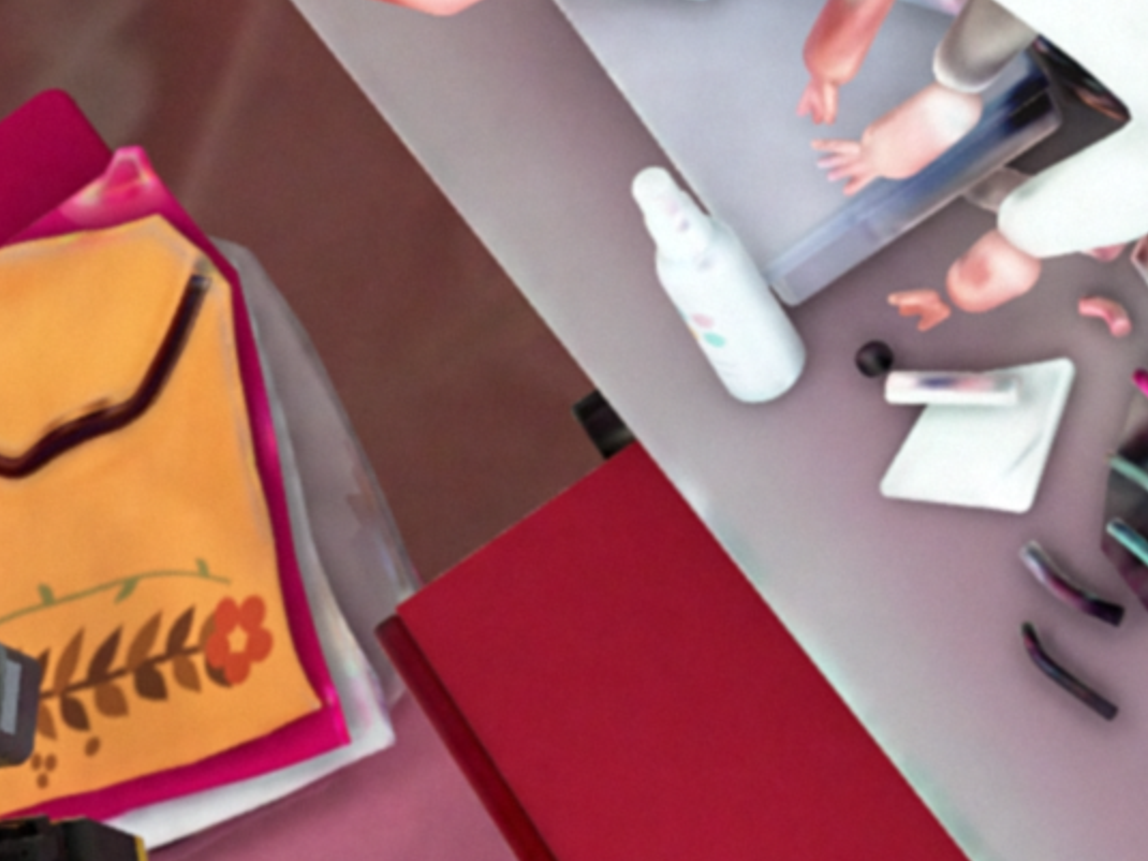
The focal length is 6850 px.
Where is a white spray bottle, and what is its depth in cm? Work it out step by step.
Position in the image: (739, 327)
Edge pixels: (695, 334), (767, 288)
Apparent span = sqrt((767 - 695)^2 + (334 - 288)^2) = 85 px
True span: about 3.0 cm
Distance from the camera = focal length * true span / apparent span = 6850 * 3.0 / 85 = 241.8 cm
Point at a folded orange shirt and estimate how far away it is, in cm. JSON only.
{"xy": [18, 520], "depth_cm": 270.8}
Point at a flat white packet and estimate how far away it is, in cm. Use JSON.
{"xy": [968, 458], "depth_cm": 238.2}
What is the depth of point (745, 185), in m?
2.448
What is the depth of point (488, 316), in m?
3.493
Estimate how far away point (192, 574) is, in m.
2.675
